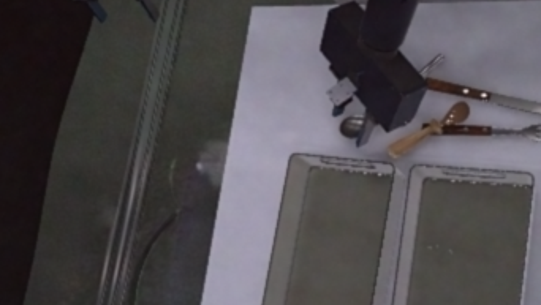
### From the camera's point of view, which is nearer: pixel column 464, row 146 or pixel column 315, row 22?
pixel column 464, row 146

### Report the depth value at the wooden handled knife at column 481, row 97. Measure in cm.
91.2

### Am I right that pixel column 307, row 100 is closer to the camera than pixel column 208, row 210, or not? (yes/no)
Yes.

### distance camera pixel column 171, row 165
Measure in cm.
183.9

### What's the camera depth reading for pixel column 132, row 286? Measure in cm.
179.1

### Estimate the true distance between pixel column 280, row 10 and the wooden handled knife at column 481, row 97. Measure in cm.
36.1

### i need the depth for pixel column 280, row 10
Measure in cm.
108.9

